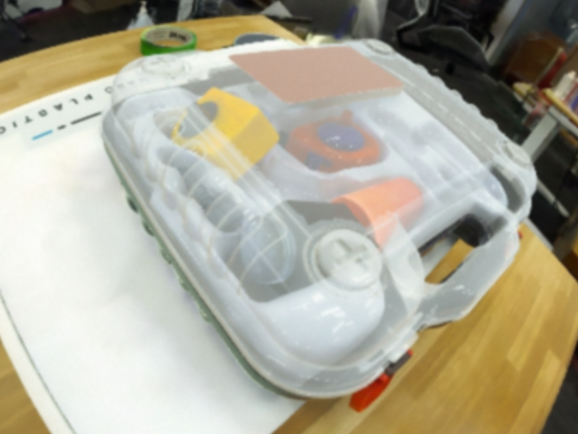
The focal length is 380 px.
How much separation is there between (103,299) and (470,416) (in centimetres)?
34.5

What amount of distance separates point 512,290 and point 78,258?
0.495 metres

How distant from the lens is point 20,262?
183 mm

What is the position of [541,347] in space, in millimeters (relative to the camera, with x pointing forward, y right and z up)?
(389, 327, -163)

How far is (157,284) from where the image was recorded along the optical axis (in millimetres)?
202

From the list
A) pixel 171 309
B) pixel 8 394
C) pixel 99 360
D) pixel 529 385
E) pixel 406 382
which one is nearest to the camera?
pixel 99 360

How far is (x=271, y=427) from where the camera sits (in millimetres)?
165

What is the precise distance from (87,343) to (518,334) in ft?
1.506

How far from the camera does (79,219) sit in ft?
0.705

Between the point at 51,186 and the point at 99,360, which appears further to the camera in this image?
the point at 51,186

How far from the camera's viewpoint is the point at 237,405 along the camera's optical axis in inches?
6.70

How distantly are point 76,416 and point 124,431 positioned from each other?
0.025 meters

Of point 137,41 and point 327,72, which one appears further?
point 137,41

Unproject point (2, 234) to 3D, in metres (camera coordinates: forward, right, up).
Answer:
(0.191, -0.181, -0.008)

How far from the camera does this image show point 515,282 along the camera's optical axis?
0.452 meters

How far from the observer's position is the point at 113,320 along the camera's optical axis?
0.591 ft

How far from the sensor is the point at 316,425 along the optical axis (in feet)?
0.901
